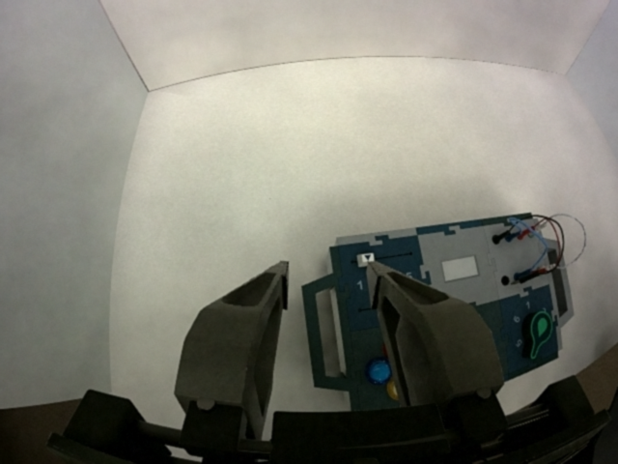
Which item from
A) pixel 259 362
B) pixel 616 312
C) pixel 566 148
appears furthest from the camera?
pixel 566 148

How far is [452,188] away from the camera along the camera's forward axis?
1.505ft

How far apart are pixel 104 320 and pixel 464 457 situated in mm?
493

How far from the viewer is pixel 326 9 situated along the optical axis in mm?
432

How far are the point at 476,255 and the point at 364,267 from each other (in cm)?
15.1

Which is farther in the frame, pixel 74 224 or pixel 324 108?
pixel 324 108

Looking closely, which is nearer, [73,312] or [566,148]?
[73,312]

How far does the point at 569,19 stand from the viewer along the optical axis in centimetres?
40.5

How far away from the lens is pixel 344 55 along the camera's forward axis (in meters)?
0.539

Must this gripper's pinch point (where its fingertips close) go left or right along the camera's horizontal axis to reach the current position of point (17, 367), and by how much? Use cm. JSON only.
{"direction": "left", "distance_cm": 32.9}

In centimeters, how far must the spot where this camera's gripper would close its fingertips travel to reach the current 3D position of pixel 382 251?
20.9

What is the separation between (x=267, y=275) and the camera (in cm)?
12.7

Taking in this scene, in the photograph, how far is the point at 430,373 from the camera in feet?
0.244

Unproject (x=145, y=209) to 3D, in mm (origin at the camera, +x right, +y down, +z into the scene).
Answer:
(-273, -38, 450)

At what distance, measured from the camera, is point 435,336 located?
0.078 metres

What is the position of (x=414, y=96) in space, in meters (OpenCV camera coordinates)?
(0.204, -0.262, 0.516)

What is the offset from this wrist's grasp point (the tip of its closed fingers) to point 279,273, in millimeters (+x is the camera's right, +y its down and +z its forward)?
(-22, -4, -27)

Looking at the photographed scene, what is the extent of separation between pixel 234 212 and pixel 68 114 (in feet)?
0.970

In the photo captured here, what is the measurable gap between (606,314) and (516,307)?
1.159 ft

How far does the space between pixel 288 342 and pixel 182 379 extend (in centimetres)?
34.4

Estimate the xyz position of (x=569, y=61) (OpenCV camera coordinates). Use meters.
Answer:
(0.743, -0.486, 0.528)

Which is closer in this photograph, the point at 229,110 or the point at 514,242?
the point at 514,242

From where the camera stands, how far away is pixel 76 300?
323 mm

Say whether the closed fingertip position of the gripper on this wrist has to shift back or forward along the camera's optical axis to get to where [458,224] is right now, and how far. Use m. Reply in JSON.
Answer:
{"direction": "forward", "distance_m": 0.204}

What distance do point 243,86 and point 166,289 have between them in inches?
15.42

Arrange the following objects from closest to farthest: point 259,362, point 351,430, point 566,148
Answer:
1. point 351,430
2. point 259,362
3. point 566,148

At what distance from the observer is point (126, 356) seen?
38.0cm
